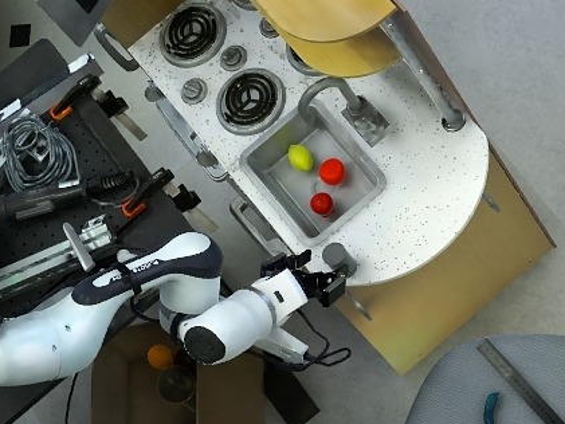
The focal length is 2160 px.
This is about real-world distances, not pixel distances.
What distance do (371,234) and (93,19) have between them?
626 mm

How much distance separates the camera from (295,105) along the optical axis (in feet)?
12.819

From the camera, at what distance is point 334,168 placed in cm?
385.3

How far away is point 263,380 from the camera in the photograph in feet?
14.136

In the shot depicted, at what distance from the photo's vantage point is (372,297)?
397.6 cm

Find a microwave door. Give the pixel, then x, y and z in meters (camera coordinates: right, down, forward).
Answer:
(75, 7), at (-0.362, -0.359, 3.776)

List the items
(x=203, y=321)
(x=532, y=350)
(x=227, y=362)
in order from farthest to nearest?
(x=227, y=362), (x=532, y=350), (x=203, y=321)

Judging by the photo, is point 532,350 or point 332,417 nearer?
point 532,350

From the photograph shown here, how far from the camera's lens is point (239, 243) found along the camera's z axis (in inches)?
177.37

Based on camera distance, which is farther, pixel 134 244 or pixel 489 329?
pixel 489 329

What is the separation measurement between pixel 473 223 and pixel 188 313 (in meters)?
0.745

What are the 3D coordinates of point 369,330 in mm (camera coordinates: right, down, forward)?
(164, 223, 4052)

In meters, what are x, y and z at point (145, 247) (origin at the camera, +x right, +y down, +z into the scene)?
(-0.237, 0.061, 3.731)

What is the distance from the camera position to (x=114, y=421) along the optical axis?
171.69 inches

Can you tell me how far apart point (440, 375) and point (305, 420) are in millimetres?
634

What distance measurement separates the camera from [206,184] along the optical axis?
4.597 m

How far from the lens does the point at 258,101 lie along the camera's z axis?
12.857ft

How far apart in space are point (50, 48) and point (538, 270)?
1.050m

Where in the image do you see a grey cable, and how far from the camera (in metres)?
[10, 134], 3.856 metres
